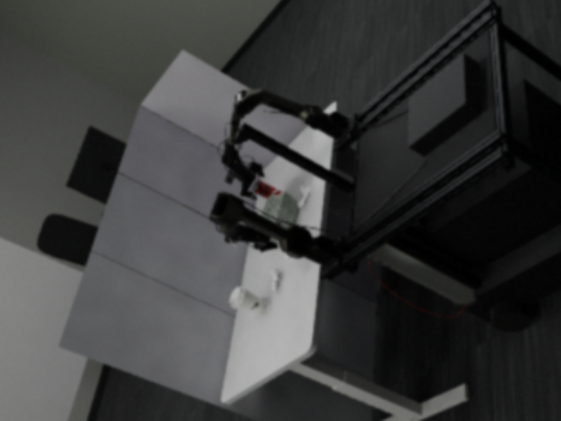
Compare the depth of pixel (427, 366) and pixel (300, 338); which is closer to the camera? pixel (300, 338)
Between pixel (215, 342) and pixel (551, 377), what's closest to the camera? pixel (551, 377)
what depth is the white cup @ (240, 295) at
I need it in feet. 9.6 feet
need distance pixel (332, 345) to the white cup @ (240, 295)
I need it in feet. 2.3 feet
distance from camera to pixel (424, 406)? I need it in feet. 10.0 feet
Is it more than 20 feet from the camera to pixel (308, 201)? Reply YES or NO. NO
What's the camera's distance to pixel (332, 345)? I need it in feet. 11.2 feet
